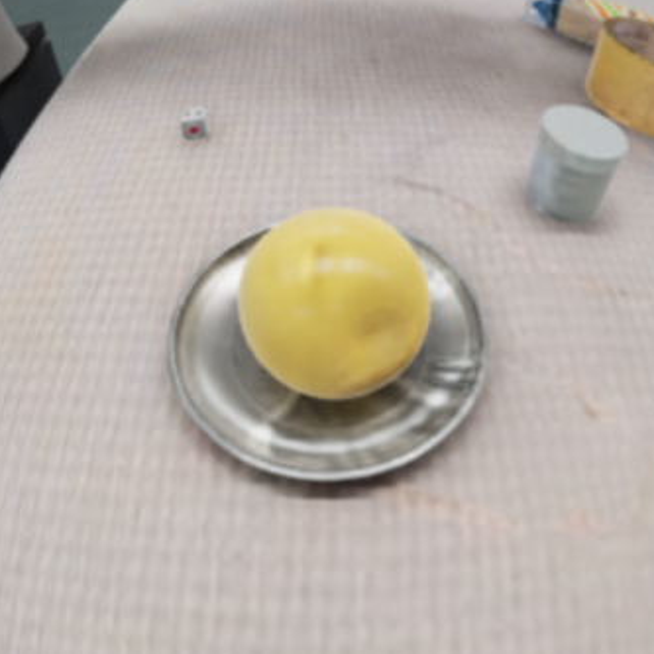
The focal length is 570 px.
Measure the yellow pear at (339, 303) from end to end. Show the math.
Real size ≈ 6.8 cm
Opposite edges: (238, 303), (430, 303)
Size in the image = 430 − 238 = 192 px
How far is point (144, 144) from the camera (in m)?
0.340
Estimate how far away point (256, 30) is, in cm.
42.8
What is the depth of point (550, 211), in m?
0.292
